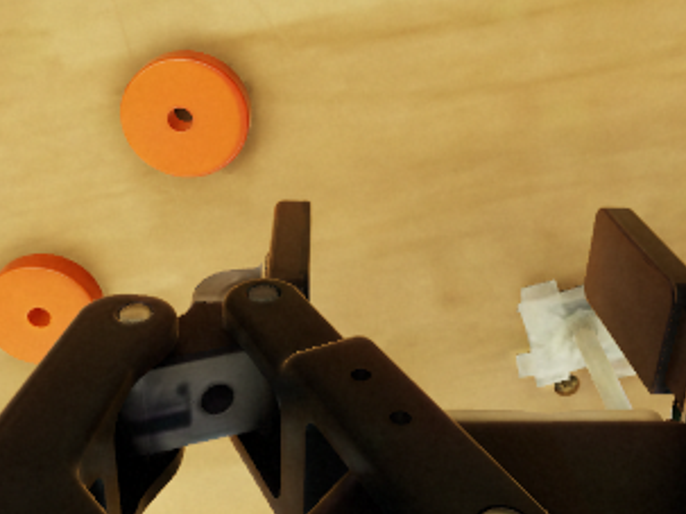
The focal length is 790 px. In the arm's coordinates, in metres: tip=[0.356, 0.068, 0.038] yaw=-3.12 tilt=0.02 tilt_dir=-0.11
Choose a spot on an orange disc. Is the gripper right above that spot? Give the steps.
Orange disc: pixel (161, 75)
Where the gripper would land: (414, 128)
Error right in the image ≈ -0.074 m
Error up in the image ≈ 0.017 m
Image right, in the arm's axes = (cos(yaw), sin(yaw)) = (cos(-3.12), sin(-3.12)) = (-1.000, -0.022)
Image up, in the arm's axes = (-sin(yaw), cos(yaw)) = (0.022, -1.000)
Move = error right * image right + error up * image up = -0.074 * (-1.000, -0.022) + 0.017 * (0.022, -1.000) = (0.074, -0.015) m
New position = tip + move = (0.356, 0.068) + (0.074, -0.015) = (0.430, 0.053) m
Distance to move = sqrt(0.074^2 + (-0.015)^2) = 0.076 m
Lined up (within 0.02 m)? 0.076 >= 0.02, so no
